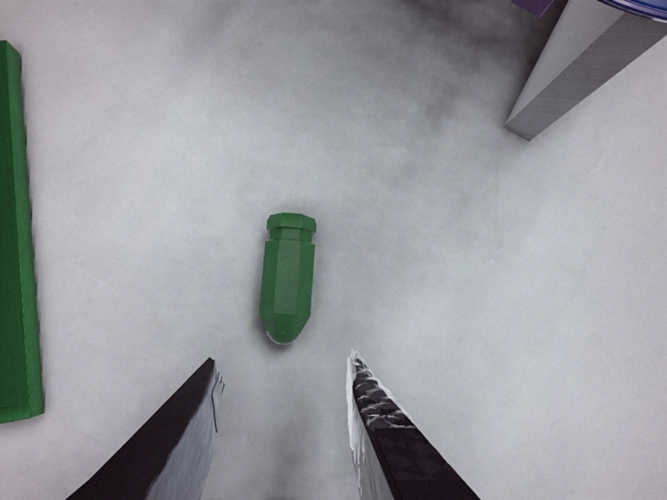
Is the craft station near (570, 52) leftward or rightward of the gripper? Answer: Right.
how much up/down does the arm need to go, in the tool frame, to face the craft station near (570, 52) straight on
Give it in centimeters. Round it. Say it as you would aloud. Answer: Up: seven centimetres.
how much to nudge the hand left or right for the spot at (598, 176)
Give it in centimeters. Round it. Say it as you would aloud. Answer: Right: twelve centimetres.
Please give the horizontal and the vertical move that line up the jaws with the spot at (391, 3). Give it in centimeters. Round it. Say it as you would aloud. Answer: Right: four centimetres / up: eight centimetres.
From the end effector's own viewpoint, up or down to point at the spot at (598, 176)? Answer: Up.
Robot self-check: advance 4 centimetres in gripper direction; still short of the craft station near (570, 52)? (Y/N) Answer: Y.
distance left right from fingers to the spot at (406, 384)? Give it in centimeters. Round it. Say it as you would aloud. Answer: Right: four centimetres.
